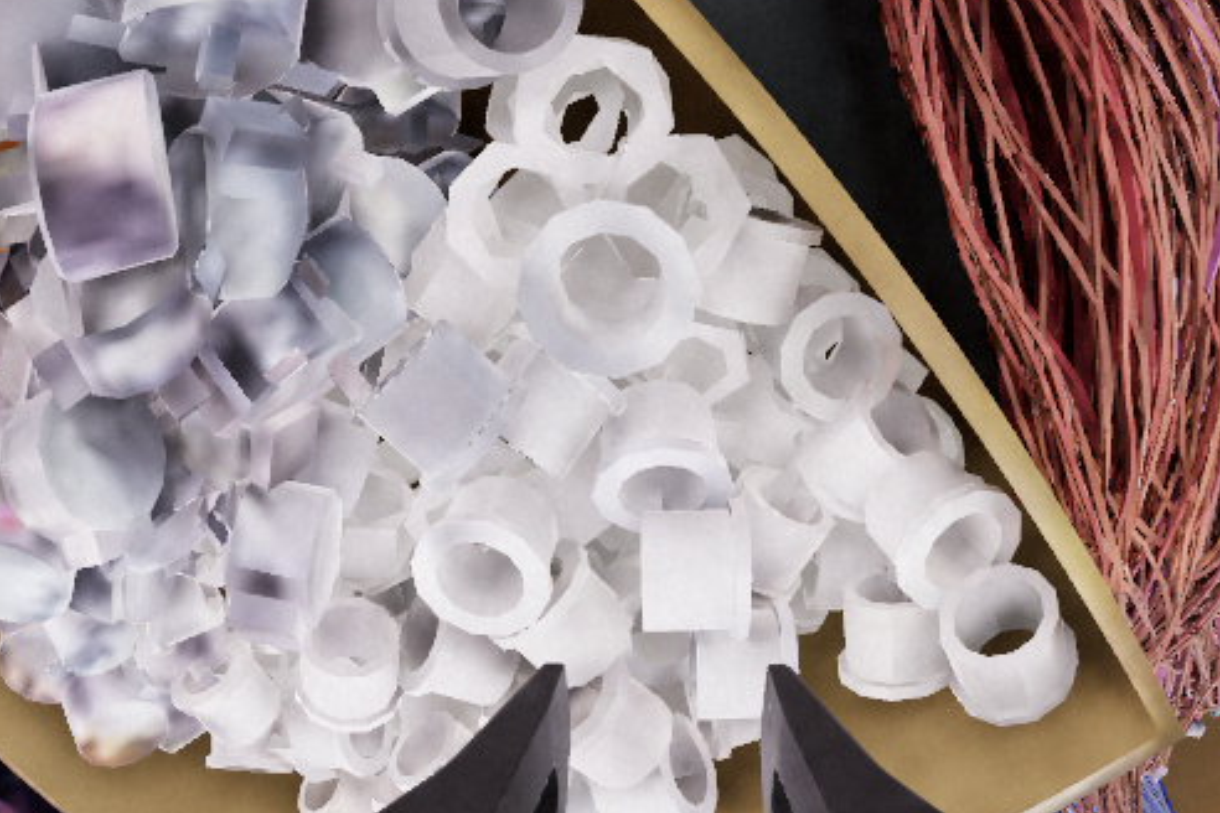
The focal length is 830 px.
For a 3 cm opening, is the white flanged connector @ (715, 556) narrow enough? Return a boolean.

true

